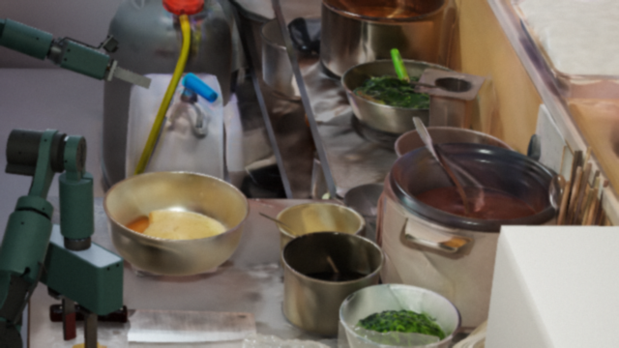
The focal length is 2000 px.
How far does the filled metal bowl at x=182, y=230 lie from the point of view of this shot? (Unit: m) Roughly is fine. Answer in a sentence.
Its depth is about 3.0 meters.
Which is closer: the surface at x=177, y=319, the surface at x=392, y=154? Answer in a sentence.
The surface at x=177, y=319 is closer to the camera.
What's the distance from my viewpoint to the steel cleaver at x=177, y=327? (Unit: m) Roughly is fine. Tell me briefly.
2.9 meters from the camera.
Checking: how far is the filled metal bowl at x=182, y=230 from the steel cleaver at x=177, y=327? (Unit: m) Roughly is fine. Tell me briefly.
~0.2 meters
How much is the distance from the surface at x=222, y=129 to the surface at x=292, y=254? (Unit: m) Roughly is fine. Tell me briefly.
1.6 meters
